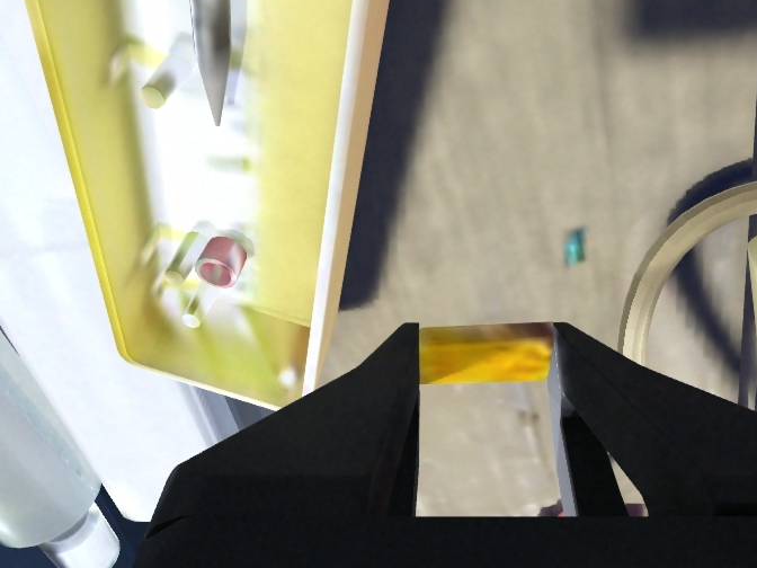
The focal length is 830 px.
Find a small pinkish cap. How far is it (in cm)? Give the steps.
Position in the image: (225, 264)
Edge pixels: (209, 285), (232, 239)
Apparent size = √((232 - 209)² + (285 - 239)²) = 51 px
Real size ≈ 1.4 cm
Depth = focal length · real size / apparent size = 830 · 1.4 / 51 = 22.8 cm
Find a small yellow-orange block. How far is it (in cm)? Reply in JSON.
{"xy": [484, 353], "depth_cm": 14.9}
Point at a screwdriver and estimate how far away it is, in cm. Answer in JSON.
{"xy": [204, 12], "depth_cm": 15.5}
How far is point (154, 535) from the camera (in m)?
0.071
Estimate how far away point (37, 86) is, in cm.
22.6
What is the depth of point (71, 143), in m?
0.166
